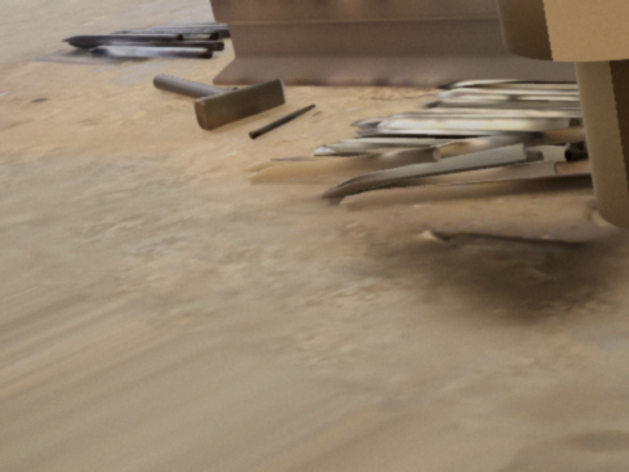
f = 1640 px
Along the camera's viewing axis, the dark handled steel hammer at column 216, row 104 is 1.5 meters out.
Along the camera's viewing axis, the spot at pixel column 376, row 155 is 1.2 meters out.
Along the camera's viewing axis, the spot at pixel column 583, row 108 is 1.0 meters out.
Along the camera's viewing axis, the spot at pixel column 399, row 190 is 1.2 meters out.
